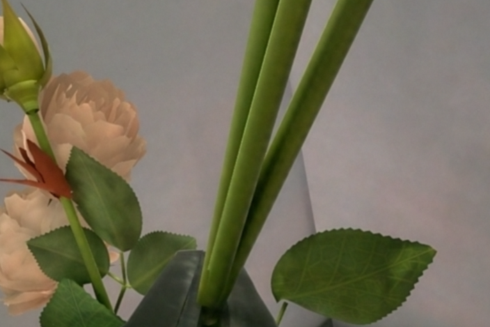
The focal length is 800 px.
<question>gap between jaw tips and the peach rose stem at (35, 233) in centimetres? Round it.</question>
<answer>16</answer>
